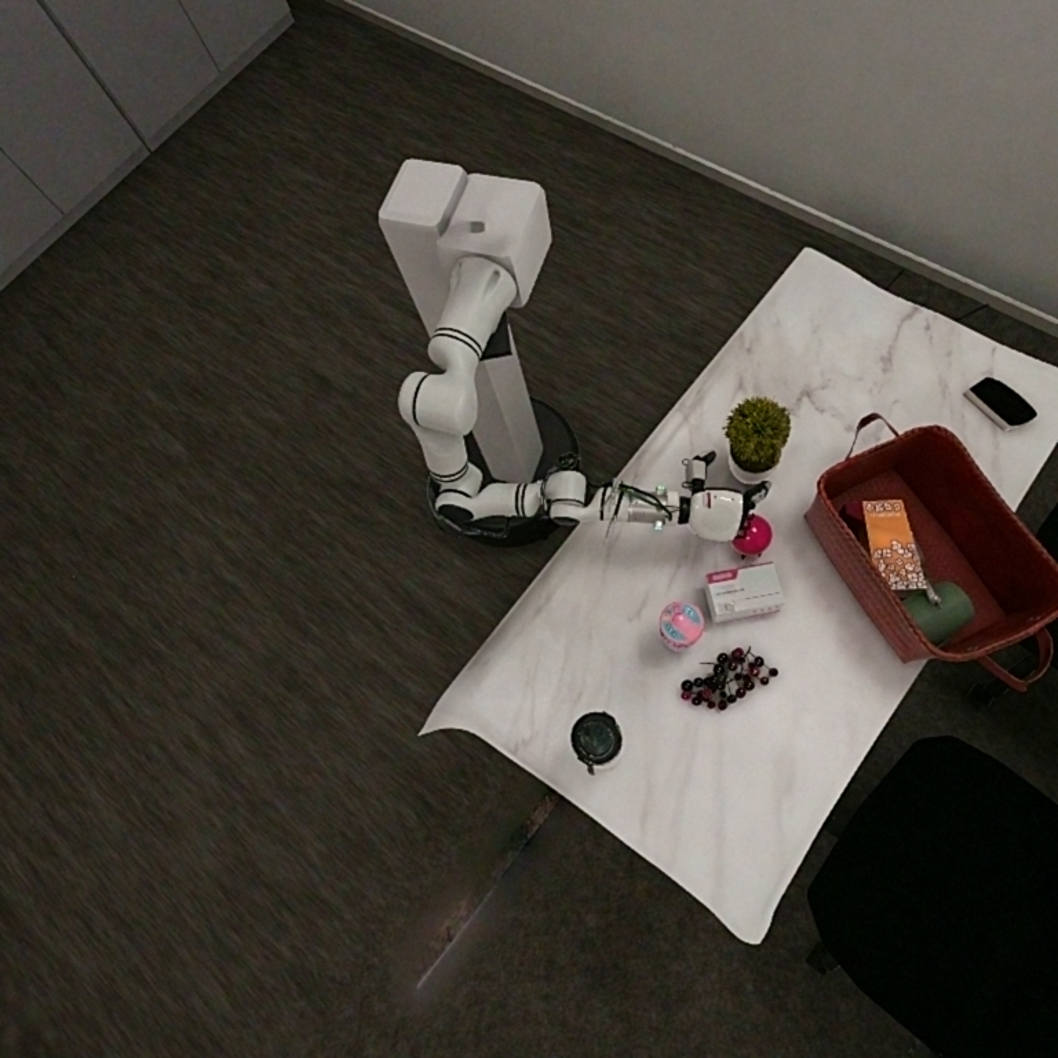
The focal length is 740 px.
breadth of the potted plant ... 0.4ft.
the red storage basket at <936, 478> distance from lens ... 4.4ft.
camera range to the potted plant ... 4.6ft.
